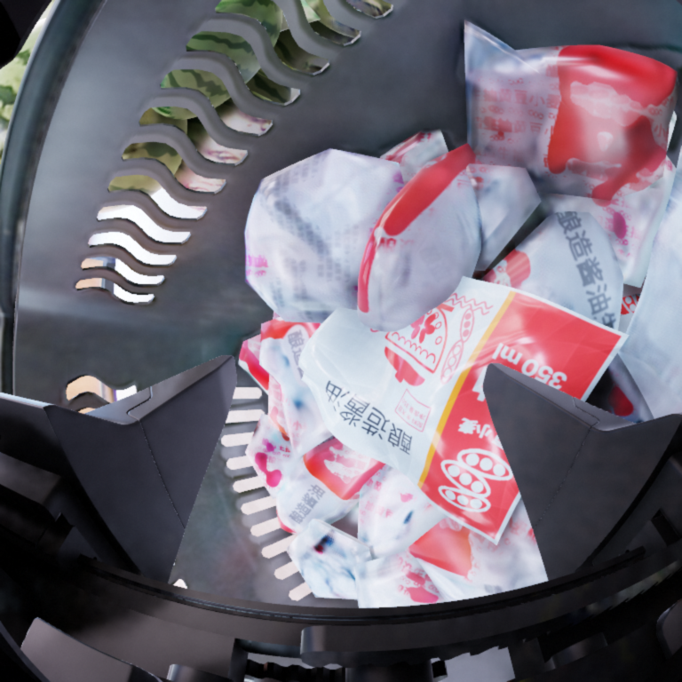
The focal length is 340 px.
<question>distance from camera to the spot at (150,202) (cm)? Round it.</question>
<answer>16 cm</answer>
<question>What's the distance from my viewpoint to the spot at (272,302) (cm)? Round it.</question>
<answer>19 cm</answer>
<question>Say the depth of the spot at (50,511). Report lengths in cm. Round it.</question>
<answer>3 cm</answer>
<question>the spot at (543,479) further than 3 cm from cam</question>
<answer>yes</answer>
